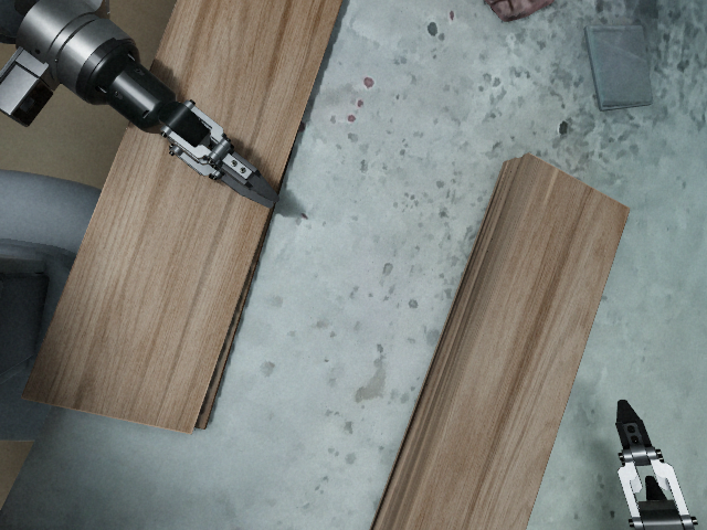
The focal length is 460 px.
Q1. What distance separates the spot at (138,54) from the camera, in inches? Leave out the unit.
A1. 17.0

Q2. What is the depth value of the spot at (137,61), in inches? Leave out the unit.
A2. 16.8

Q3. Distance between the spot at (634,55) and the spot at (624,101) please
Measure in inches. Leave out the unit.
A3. 3.1

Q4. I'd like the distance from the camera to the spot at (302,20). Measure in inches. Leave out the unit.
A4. 22.7

